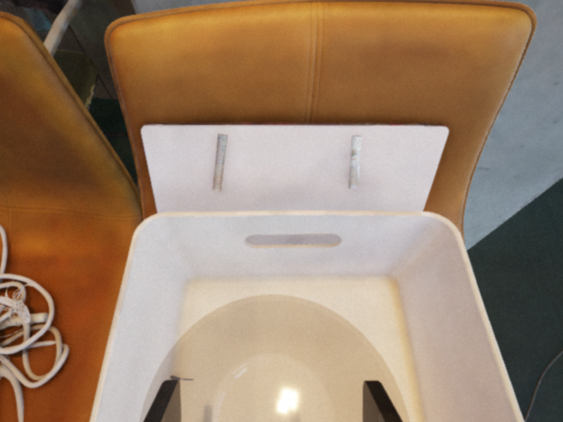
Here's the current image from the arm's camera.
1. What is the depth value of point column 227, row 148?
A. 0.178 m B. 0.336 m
B
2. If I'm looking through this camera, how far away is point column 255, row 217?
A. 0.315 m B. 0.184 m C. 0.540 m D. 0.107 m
A
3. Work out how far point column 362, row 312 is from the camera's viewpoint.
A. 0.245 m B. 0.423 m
B
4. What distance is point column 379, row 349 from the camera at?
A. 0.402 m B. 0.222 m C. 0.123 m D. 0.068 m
A
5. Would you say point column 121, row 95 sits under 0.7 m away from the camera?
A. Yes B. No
A
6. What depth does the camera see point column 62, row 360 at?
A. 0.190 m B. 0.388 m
B
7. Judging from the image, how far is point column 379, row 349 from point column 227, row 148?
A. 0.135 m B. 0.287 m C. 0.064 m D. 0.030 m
B
